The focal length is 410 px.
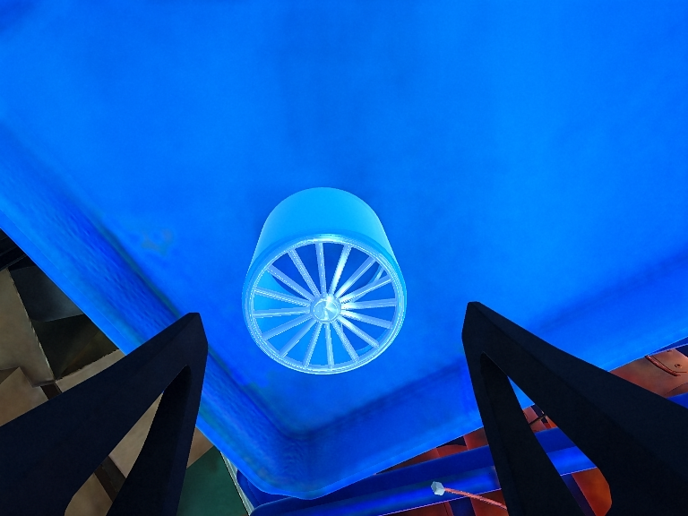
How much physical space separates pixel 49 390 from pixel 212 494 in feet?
2.037

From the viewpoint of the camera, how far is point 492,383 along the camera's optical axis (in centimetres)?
10.5

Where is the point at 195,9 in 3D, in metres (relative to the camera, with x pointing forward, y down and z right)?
(0.142, -0.087, -0.052)

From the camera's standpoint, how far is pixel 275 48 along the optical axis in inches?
5.84

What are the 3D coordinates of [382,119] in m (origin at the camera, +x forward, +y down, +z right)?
(0.160, -0.054, 0.015)

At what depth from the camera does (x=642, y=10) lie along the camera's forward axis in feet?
0.489

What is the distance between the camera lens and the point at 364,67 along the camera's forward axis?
152 millimetres

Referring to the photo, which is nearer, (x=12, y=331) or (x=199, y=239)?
(x=199, y=239)

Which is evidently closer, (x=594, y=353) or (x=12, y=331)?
(x=594, y=353)

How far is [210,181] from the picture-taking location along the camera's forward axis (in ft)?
0.545

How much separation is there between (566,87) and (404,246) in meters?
0.089

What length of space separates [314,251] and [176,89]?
0.083m

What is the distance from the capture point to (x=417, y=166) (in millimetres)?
168

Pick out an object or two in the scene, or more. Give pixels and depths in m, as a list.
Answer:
- clear housing [336,219]: 0.131 m

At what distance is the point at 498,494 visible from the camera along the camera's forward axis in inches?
8.20

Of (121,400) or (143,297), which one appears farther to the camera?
(143,297)

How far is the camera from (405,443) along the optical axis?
0.195 metres

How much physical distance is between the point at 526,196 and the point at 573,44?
5.9cm
